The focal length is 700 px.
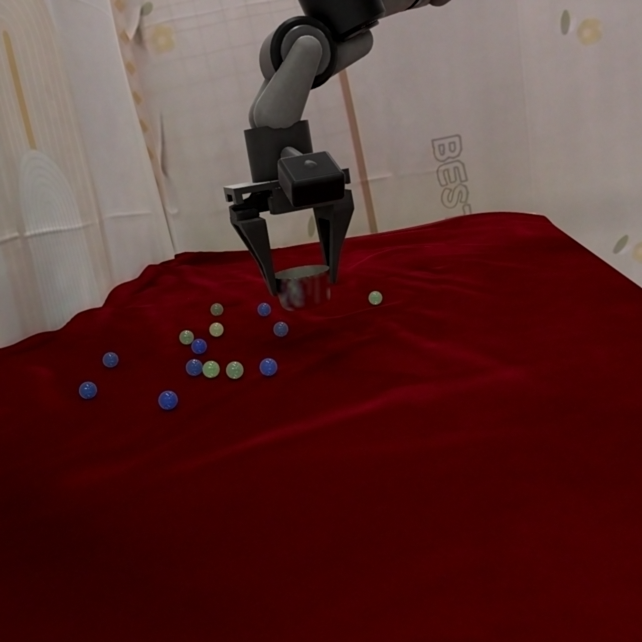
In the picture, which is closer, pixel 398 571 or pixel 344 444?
pixel 398 571

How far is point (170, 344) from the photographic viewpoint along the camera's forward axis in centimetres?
70.3

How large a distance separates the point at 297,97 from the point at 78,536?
378mm

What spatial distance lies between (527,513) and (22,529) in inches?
10.25

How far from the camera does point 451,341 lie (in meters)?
0.57

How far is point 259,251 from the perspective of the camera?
600 millimetres

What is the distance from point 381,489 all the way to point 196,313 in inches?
19.96

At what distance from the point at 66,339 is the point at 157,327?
96 millimetres

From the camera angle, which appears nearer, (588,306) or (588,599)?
(588,599)

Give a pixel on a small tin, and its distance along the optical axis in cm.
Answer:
(315, 284), 61.9 cm

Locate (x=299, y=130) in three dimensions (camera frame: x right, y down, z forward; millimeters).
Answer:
(-18, -160, 589)

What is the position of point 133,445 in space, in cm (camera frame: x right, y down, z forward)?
(-12.4, 8.2, 46.4)

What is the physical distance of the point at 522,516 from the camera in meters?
0.31

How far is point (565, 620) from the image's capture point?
24.5 centimetres

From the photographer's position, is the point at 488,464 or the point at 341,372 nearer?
the point at 488,464

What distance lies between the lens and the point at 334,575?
293 mm

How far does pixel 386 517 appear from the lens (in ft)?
1.08

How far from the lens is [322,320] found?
0.70 metres
